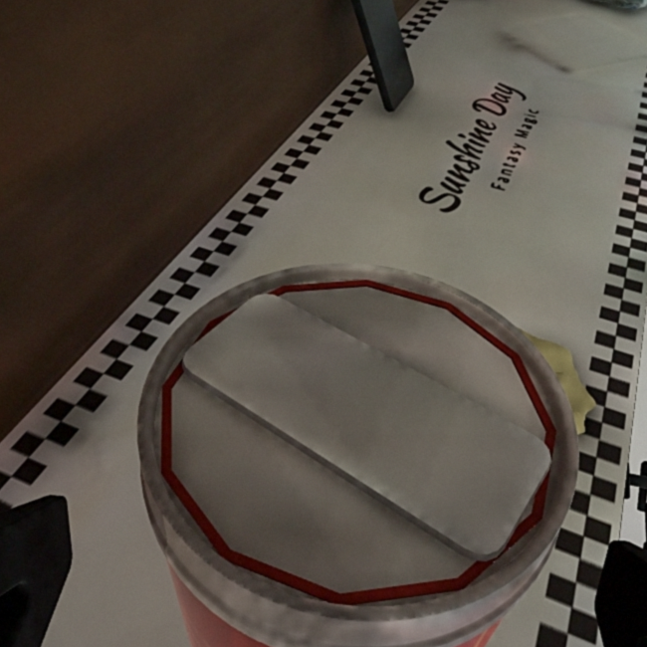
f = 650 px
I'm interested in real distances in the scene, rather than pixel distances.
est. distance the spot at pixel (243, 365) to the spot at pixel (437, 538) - 38 millimetres
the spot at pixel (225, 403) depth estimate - 98 millimetres
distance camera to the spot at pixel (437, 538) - 83 millimetres
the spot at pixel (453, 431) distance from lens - 94 millimetres
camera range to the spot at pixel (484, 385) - 103 millimetres
